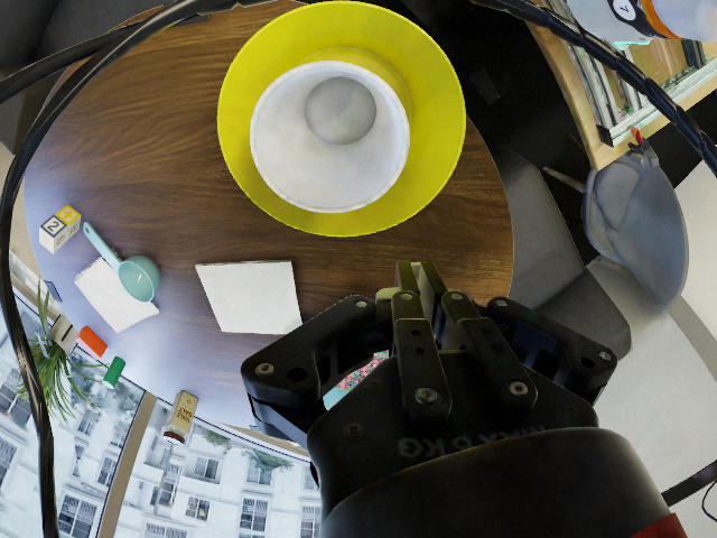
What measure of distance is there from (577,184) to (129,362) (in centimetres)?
152.8

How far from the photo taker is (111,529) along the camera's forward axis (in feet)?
1.558

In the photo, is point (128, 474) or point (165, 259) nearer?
point (165, 259)

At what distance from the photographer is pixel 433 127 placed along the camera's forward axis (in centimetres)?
22.5

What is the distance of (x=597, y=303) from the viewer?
42.19 inches

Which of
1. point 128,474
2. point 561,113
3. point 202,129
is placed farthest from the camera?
point 561,113

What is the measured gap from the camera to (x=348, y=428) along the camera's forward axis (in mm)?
69

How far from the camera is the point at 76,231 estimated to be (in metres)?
0.309

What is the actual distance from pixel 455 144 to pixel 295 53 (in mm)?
140

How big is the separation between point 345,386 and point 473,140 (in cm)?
35.6

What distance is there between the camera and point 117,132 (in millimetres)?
246

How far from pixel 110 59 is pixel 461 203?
0.306 metres

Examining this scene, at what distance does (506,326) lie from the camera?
0.117 m

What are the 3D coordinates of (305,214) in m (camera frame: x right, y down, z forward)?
(-0.043, -0.044, 0.253)

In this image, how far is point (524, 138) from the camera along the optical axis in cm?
122.1

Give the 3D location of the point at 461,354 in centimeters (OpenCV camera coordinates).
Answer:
(3.3, 2.7, 9.6)

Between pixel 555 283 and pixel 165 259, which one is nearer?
pixel 165 259

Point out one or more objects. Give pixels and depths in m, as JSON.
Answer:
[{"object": "teal measuring cup", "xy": [146, 283], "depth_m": 0.357}, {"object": "potted plant", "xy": [63, 335], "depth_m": 0.635}, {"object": "green cylinder", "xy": [117, 367], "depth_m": 0.475}, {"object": "chair", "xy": [613, 204], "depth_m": 0.901}, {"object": "spice jar", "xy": [178, 418], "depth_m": 0.495}, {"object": "white napkin", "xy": [266, 296], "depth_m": 0.377}]
